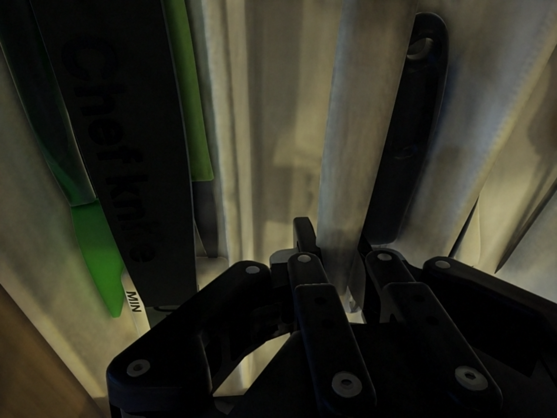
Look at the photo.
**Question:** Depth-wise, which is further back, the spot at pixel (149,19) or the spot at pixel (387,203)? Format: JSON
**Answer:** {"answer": "spot at pixel (387,203)"}

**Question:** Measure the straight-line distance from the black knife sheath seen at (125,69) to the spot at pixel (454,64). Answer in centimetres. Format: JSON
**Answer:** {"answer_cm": 12.0}

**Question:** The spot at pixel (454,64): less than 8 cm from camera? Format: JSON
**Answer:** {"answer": false}

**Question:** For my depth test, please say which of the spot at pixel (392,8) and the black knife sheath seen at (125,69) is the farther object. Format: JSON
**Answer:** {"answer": "black knife sheath seen at (125,69)"}

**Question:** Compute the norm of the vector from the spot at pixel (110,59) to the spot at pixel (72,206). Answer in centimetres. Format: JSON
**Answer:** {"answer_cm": 8.3}

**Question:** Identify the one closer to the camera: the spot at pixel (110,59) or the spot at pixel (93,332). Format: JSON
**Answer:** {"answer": "spot at pixel (110,59)"}

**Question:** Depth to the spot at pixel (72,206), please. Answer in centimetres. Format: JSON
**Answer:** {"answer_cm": 17.7}

